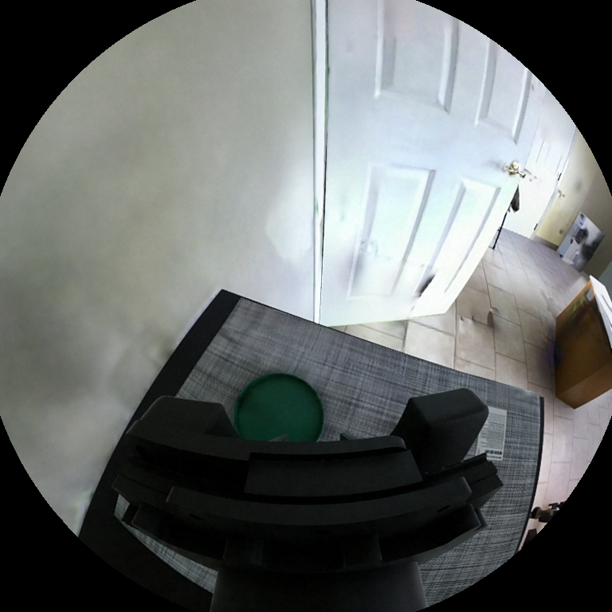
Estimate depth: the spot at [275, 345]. 0.240 m.
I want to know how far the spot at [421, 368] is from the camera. 0.217 m.
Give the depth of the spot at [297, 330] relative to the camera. 0.251 m.
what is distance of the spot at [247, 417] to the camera 0.190 m.
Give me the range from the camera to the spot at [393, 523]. 0.021 m.
